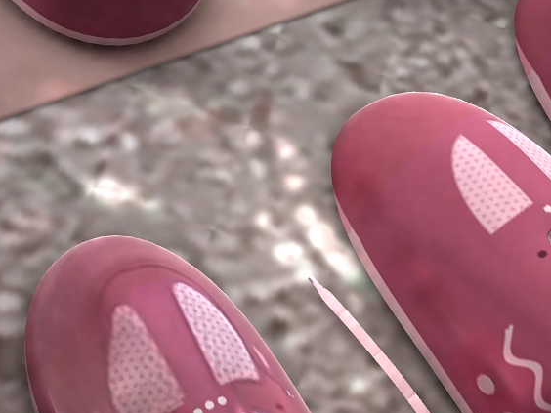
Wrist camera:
The estimated depth of the pale pink shoelace at 413,399 from the camera is 41.4 cm.
Seen from the camera, point 527,236 lies at a depth of 37.9 cm.
Between point 549,345 and point 356,142, the nearer to the camera turns out to be point 549,345.
The distance from point 542,406 to the pale pink shoelace at 413,399 is 6.3 cm.
Of point 216,341 and point 420,186, the one in front from the camera's view is point 216,341.
